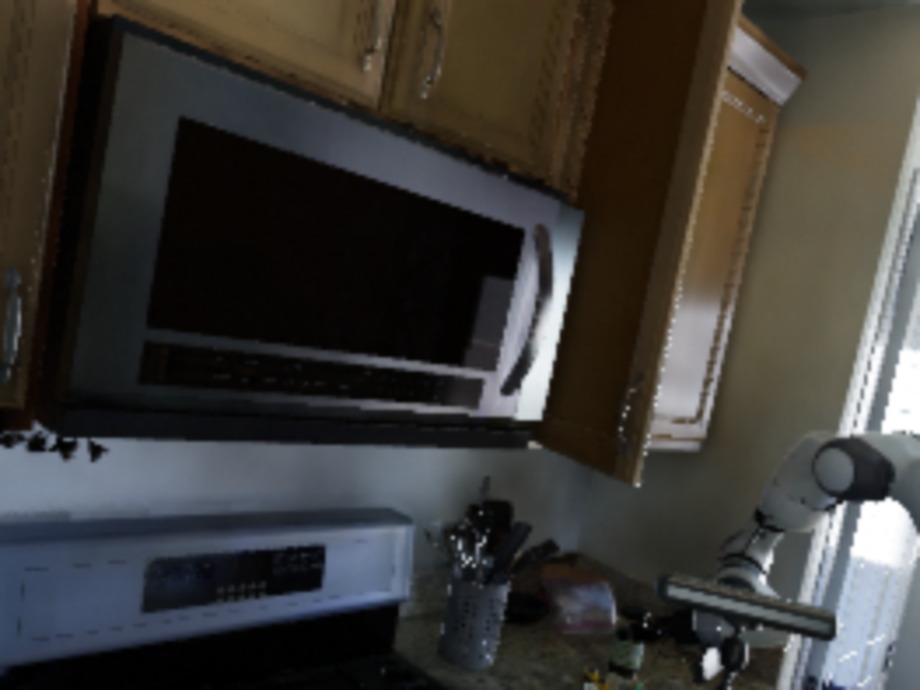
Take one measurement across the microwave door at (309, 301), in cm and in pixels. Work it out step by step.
Real size ≈ 37.9 cm
Edge pixels: (292, 416), (339, 115)
Apparent size = √((339 − 292)² + (416 − 115)²) = 305 px
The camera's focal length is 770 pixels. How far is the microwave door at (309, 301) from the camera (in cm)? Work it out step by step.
Depth = focal length × real size / apparent size = 770 × 37.9 / 305 = 95.7 cm
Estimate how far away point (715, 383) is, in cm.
188.5
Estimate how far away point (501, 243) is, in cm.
117.7
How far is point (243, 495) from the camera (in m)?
1.434
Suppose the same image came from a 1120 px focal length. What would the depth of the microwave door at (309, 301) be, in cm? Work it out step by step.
Depth = focal length × real size / apparent size = 1120 × 37.9 / 305 = 139.2 cm
